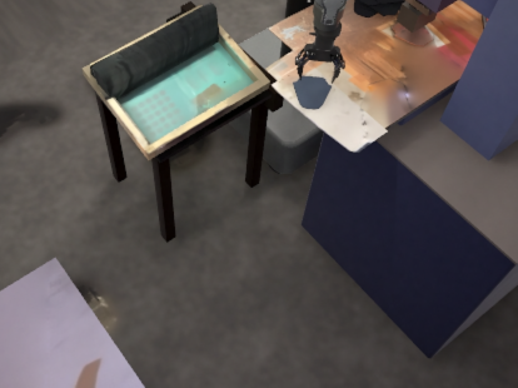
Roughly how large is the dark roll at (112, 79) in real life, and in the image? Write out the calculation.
Real size ≈ 13.6 cm
Edge pixels: (101, 58), (122, 96)
Apparent size = √((122 - 101)² + (96 - 58)²) = 43 px
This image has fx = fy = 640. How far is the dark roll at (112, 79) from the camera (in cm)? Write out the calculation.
Depth = focal length · real size / apparent size = 640 · 13.6 / 43 = 202.4 cm
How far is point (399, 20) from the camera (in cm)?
191.8
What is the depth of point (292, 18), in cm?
201.6
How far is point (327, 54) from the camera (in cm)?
165.6
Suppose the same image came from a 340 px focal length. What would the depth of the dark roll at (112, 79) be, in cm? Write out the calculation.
Depth = focal length · real size / apparent size = 340 · 13.6 / 43 = 107.5 cm
